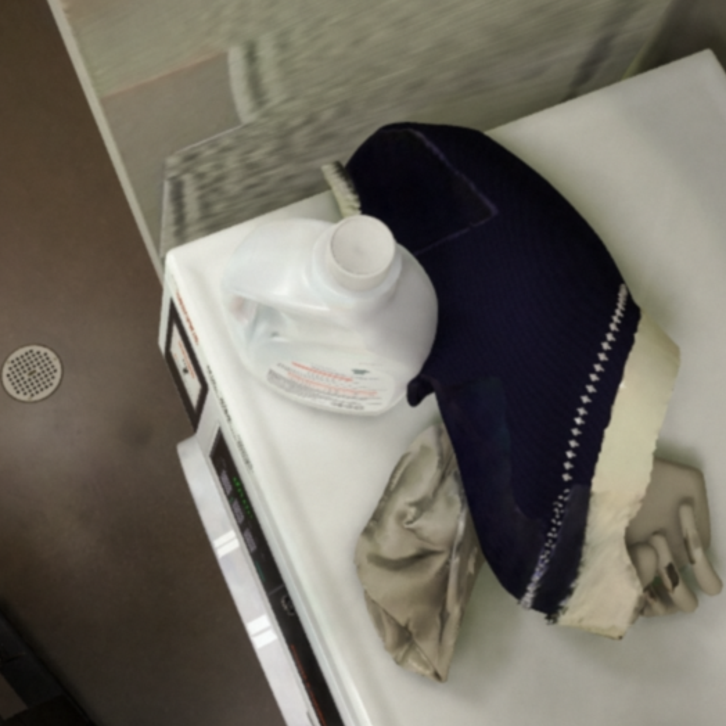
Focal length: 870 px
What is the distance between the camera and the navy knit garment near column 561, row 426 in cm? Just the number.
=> 71
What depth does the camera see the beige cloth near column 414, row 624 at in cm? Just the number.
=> 77
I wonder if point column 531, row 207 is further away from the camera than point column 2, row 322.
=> No
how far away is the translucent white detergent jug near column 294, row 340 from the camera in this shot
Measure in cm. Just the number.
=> 67
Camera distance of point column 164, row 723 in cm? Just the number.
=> 180
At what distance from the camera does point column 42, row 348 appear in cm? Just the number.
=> 198
